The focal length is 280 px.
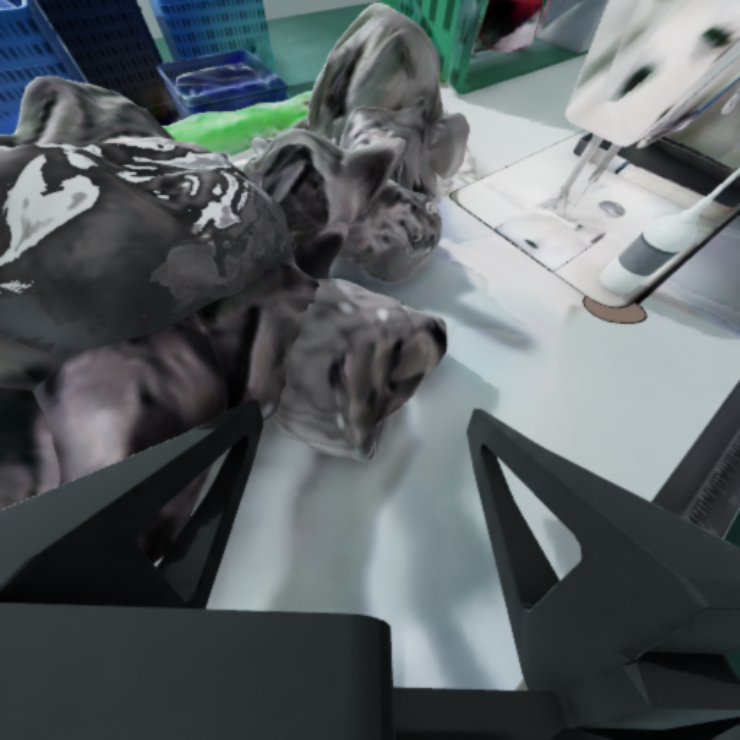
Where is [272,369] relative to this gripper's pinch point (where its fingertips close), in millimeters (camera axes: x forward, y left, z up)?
(6, 42, 19)

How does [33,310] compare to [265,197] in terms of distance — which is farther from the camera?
[265,197]

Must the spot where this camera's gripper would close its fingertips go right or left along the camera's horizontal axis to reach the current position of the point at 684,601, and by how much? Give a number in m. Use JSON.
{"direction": "right", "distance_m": 0.048}

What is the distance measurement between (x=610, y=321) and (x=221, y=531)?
264 mm

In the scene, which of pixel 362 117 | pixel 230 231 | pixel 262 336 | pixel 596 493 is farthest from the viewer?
pixel 362 117

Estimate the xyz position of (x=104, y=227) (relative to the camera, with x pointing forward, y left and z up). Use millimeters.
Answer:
(71, 68, 36)

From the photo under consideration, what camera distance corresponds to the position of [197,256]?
0.088m

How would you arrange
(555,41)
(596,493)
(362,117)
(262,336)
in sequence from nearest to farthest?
(596,493)
(262,336)
(362,117)
(555,41)

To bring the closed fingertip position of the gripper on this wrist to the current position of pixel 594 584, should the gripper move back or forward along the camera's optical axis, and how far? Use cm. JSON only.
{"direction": "back", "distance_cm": 6.1}

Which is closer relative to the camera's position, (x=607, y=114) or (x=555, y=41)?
(x=607, y=114)

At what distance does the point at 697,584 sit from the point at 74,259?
0.140 m

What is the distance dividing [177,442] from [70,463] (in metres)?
0.036

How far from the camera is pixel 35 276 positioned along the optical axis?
67mm

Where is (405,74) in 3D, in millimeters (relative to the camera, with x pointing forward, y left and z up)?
(193, -25, 207)

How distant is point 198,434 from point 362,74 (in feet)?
0.904

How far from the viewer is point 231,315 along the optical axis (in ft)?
0.383

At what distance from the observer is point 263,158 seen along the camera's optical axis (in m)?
0.171

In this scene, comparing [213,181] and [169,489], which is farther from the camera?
[213,181]

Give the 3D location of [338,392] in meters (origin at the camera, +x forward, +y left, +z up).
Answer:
(0.120, 0.014, -0.010)

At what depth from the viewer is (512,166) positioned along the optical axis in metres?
0.291

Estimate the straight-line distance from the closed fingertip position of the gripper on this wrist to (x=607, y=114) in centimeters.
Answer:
24.4

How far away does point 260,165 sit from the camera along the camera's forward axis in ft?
0.574

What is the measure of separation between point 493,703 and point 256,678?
0.208 feet

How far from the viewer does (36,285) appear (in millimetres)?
67

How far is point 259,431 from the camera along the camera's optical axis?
11.5 cm

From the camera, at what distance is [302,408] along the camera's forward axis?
0.126 meters

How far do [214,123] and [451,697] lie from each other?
0.416 meters
